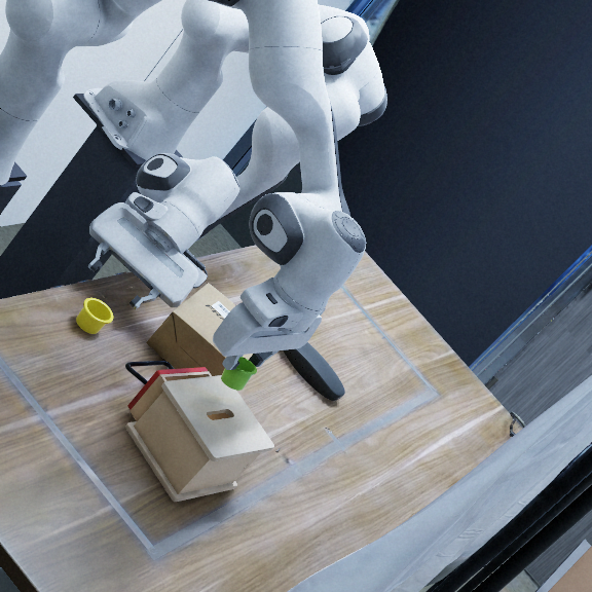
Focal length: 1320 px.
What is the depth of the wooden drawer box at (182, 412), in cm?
212.9
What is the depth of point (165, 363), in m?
2.157
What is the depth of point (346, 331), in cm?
274.9
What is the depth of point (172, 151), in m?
2.713
